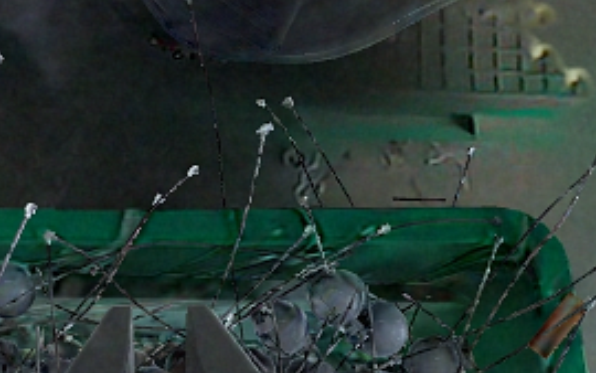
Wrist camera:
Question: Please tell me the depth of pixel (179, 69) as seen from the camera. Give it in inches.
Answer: 33.9 inches.

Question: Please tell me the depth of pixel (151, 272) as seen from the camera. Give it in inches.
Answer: 14.7 inches.

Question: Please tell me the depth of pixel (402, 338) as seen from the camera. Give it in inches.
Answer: 14.1 inches.

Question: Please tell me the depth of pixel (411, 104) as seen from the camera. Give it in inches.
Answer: 34.9 inches.

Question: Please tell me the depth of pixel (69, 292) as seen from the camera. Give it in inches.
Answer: 14.6 inches.

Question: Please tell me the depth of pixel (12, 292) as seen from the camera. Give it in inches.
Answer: 13.7 inches.

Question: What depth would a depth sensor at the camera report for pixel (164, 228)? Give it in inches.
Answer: Maybe 13.5 inches.

